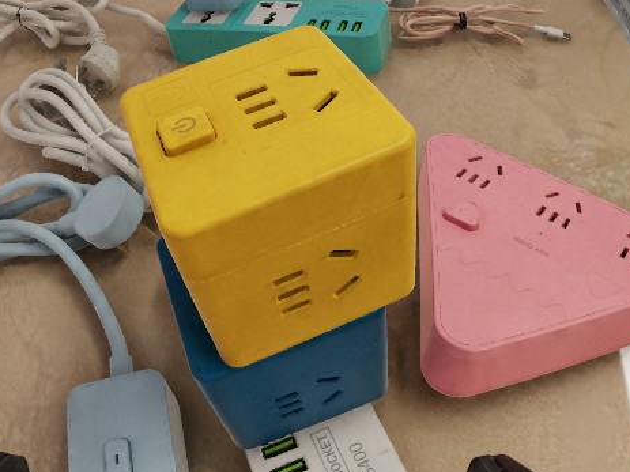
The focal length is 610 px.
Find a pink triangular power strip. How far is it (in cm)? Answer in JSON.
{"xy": [491, 295], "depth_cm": 21.3}
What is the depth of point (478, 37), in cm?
40.2
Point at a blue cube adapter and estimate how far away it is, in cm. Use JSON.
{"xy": [344, 376], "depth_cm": 18.7}
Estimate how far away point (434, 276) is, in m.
0.22
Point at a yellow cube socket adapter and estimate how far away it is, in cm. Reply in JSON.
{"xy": [238, 208], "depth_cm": 12.4}
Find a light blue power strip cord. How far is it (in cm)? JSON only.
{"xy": [109, 324], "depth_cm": 27.4}
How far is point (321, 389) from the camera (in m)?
0.19
